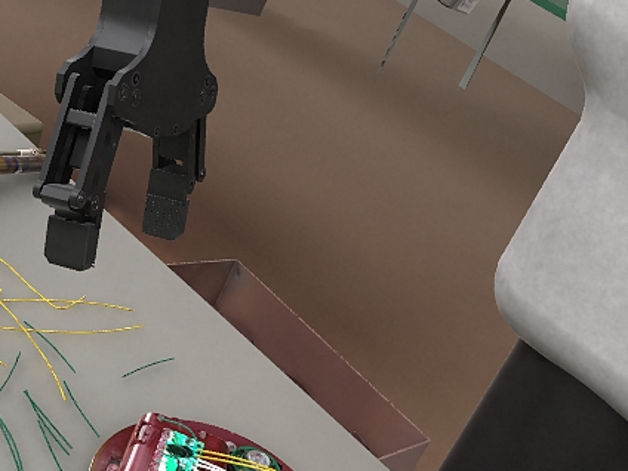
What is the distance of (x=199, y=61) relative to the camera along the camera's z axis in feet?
1.394

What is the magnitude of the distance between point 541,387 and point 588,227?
0.107 meters

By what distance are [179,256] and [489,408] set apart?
1754mm

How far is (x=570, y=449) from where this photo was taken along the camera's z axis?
582 mm

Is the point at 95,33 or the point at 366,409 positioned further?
the point at 366,409

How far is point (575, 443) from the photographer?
1.902 ft

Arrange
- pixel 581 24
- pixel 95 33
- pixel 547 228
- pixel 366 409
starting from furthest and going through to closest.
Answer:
pixel 366 409 > pixel 547 228 > pixel 581 24 > pixel 95 33

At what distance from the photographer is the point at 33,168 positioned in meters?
0.700

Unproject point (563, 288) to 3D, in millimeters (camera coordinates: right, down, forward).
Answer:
(142, 30, 561)

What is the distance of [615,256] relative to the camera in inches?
21.30

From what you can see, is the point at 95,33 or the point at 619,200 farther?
the point at 619,200

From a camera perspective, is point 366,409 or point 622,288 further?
point 366,409

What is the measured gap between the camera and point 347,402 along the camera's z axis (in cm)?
146.7

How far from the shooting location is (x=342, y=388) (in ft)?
4.828

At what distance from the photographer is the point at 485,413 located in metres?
0.636

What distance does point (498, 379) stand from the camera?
637 mm

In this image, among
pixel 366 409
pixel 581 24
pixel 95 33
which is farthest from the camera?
pixel 366 409

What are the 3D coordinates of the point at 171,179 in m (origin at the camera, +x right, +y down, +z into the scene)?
(-0.065, -0.025, 0.454)

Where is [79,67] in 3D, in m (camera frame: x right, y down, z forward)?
(-0.089, -0.064, 0.380)

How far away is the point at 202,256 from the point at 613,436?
1.865 meters

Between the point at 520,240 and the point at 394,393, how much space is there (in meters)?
1.671

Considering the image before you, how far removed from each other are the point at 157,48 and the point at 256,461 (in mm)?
229

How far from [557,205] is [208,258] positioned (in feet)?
6.134
